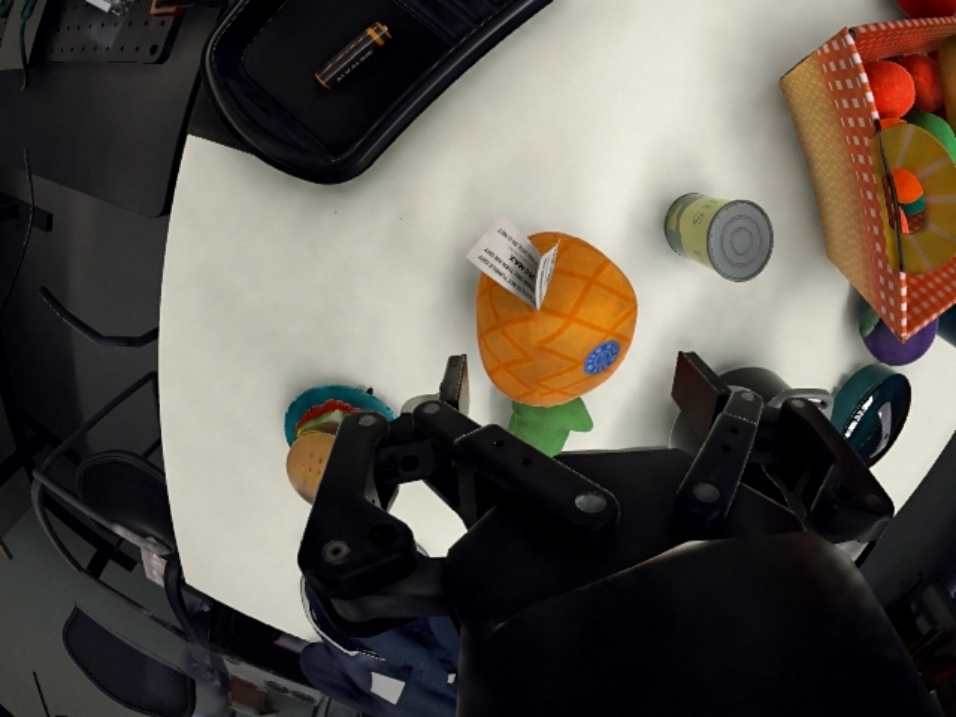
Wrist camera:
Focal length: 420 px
in-plane offset from the tool axis to the small tin can @ (705, 224) - 3 inches right / 2 inches up
pixel (544, 390) offset above or below gripper aim (wrist camera) - 1 inch down
in-plane offset from the tool axis to the battery @ (335, 67) - 5 inches left / 6 inches up
fingertip plane to the battery @ (335, 67) - 3 inches
offset from gripper axis to pixel (529, 8) - 1 inch left / 7 inches up
required lateral move for the stuffed pineapple @ (537, 330) - Left
